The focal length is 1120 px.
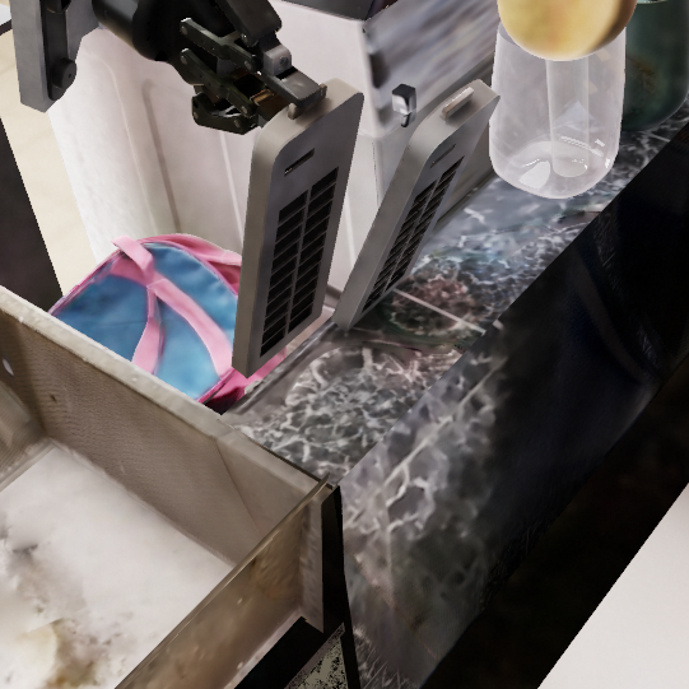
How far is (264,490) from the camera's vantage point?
91.9cm

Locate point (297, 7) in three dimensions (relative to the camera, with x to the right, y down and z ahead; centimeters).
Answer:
(-5.1, -36.7, 122.6)

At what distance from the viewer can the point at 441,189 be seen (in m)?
0.903

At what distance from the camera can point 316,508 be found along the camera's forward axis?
2.888 ft

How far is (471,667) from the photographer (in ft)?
5.582

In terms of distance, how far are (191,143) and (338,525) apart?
765 millimetres

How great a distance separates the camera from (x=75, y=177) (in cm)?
180.9

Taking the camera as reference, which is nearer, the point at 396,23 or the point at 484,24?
the point at 396,23

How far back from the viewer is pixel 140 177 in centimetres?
167.6

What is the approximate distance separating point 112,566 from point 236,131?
46.1 centimetres

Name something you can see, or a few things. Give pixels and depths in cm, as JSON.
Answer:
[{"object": "clear plastic container", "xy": [572, 112], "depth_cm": 103.2}, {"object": "grey rectangular panel", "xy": [277, 220], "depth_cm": 77.0}]

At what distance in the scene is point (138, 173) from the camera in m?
1.675

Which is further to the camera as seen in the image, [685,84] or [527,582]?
[527,582]

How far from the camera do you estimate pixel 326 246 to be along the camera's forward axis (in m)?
0.871

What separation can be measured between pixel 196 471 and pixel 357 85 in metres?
0.492

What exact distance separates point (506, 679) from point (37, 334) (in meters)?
0.976

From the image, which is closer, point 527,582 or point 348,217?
point 348,217

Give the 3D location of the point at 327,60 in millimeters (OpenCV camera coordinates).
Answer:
(-18, -313, 1242)
